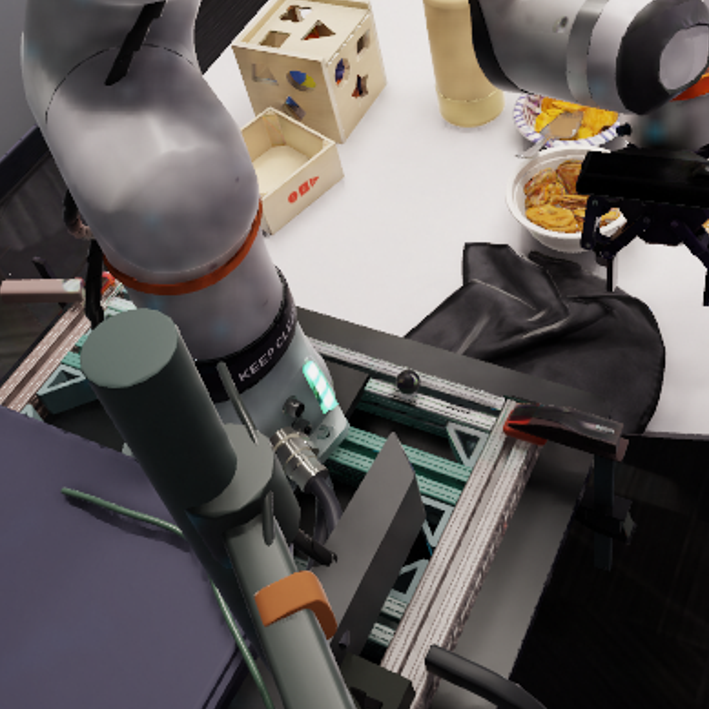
Q: Measure how much further back the wooden shape sorter cube at 339,115 is relative to the point at 618,383.
A: It's 283 mm farther away.
Q: How long would a straight line from the point at 339,443 to the point at 117,174 be?
A: Estimated: 380 mm.
Q: How far does the point at 117,174 lie from the point of view of this shot?
A: The camera is 544 mm from the point at 117,174.
Q: Now find how far the point at 618,383 is from the point at 527,361.
A: Approximately 99 mm.
Q: Using depth, how far is the wooden shape sorter cube at 339,115 from the point at 88,55?
A: Estimated: 705 mm.
Q: the depth at the point at 527,361?
A: About 1031 mm.
Q: Tell me if the point at 6,688 is nearer to the camera than 300 mm.
A: nope
